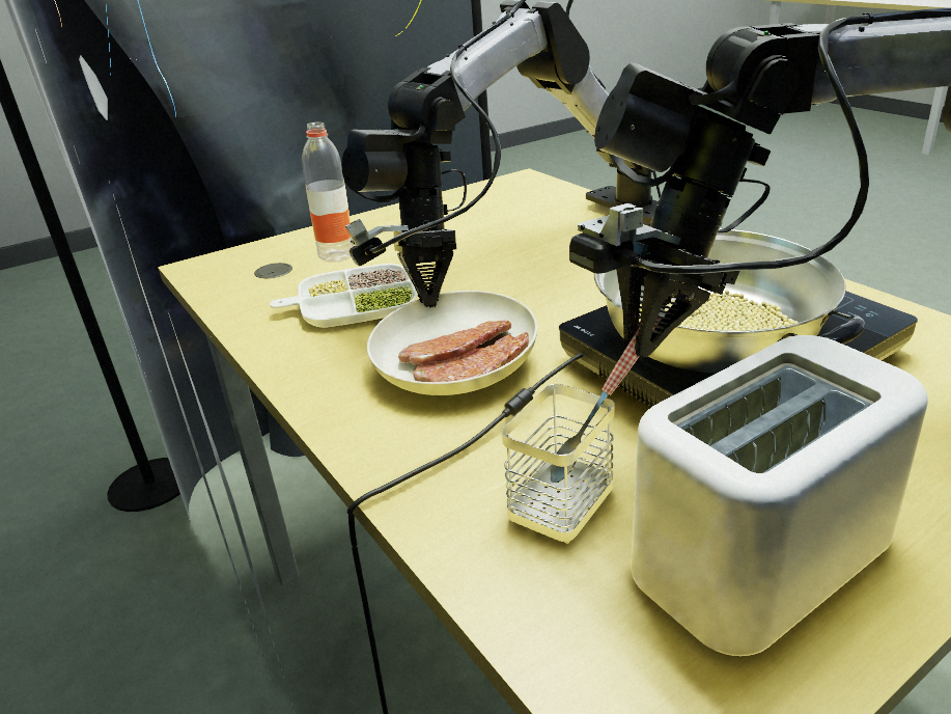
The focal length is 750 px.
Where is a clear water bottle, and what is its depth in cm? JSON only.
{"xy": [323, 191], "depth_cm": 119.3}
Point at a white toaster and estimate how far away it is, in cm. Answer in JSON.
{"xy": [757, 514], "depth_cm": 49.4}
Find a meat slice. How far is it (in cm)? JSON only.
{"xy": [486, 332], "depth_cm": 94.0}
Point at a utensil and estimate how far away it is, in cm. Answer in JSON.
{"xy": [572, 443], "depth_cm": 68.7}
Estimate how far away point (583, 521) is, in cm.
68.7
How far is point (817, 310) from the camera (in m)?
0.868
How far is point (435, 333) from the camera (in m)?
0.989
